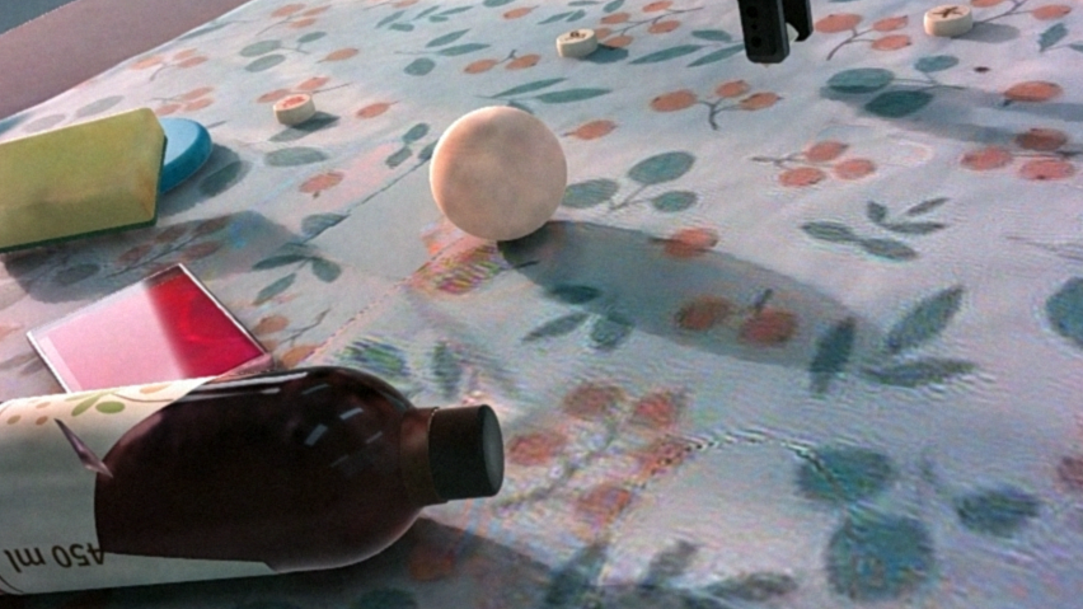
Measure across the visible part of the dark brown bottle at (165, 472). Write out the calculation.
Real span ≈ 6.3 cm
Edges: (157, 382), (176, 582)
Span in the image = √((176 − 157)² + (582 − 382)²) = 201 px
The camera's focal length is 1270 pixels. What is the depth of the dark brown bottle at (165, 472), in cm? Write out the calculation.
Distance from the camera = focal length × real span ÷ span in the image = 1270 × 6.3 ÷ 201 = 39.8 cm
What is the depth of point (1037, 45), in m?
0.658
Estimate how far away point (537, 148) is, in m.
0.561
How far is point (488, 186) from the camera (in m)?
0.555
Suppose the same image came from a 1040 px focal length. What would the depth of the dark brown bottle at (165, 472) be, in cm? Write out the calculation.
Distance from the camera = focal length × real span ÷ span in the image = 1040 × 6.3 ÷ 201 = 32.6 cm
